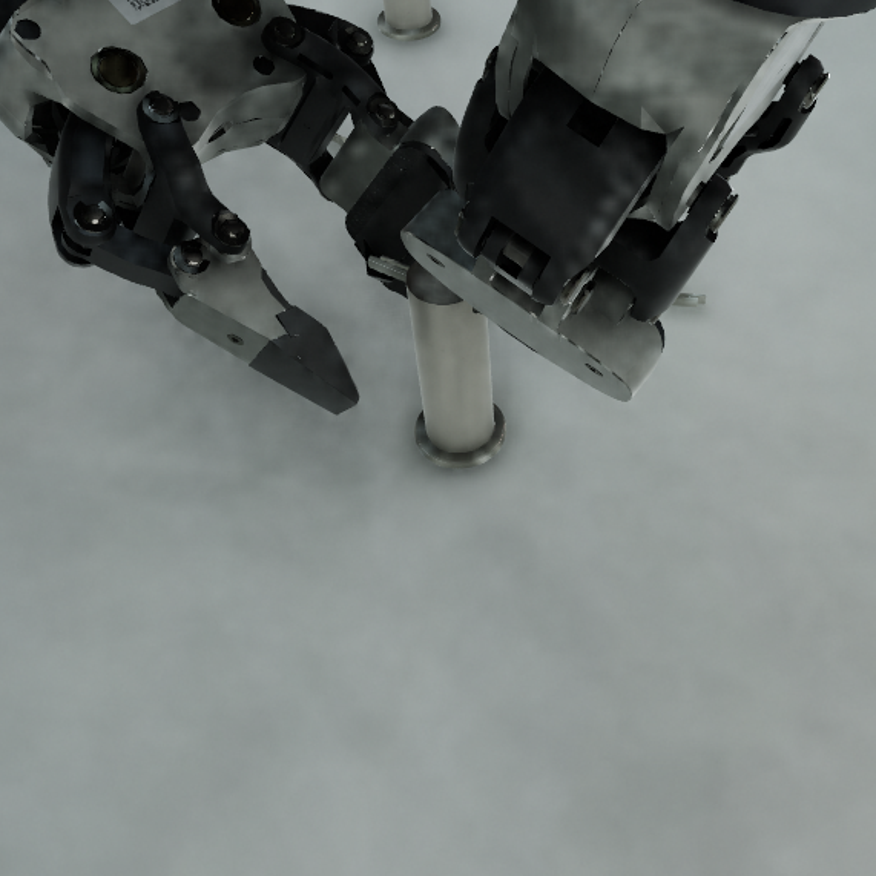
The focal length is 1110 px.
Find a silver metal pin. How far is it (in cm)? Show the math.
Location: (471, 413)
Opposite edges: (417, 366), (490, 362)
Span in pixels = sqrt((490 - 417)^2 + (366 - 362)^2) = 73 px
Physical span ≈ 2.0 cm
Depth = focal length * physical span / span in pixels = 1110 * 2.0 / 73 = 30.4 cm
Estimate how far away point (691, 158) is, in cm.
17.0
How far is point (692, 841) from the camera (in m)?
0.250
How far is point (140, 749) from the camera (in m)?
0.262
